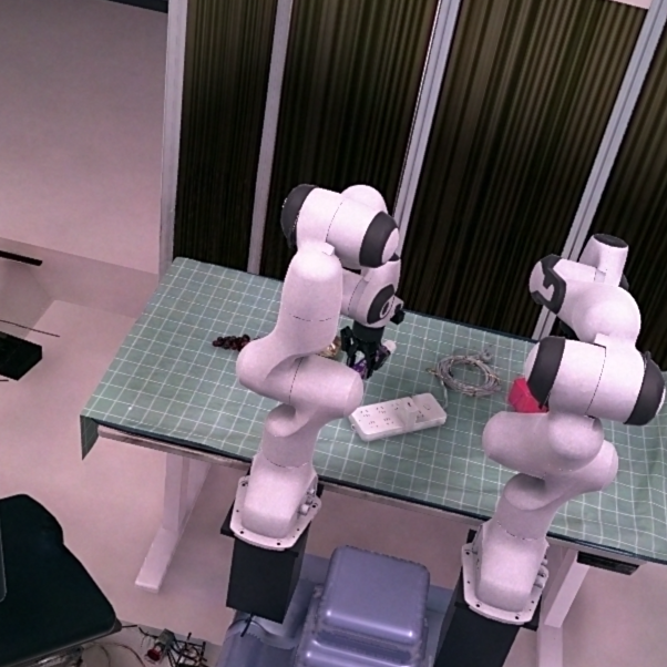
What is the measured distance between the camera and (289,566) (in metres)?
2.11

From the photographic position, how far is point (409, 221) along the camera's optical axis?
293.7 centimetres

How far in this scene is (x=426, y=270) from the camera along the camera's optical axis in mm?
3017

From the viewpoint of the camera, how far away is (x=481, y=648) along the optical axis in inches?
82.75

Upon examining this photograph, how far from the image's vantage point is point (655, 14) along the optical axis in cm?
240.0

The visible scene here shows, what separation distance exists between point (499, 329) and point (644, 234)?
0.57 m

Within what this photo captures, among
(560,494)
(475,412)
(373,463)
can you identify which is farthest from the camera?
(475,412)

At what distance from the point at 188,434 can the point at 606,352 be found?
1043mm

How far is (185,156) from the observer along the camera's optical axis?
2.69 meters

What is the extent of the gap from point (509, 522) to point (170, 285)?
1205 millimetres

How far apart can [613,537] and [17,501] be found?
54.98 inches

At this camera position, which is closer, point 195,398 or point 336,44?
point 195,398

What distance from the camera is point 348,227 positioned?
1686mm

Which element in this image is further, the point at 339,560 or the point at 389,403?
the point at 389,403

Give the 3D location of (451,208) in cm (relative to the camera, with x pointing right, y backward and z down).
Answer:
(35.1, -287.3, -37.0)

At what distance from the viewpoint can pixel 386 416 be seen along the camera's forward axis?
2.31m

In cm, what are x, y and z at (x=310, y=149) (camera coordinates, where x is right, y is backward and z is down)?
(-7.1, -301.8, -57.5)
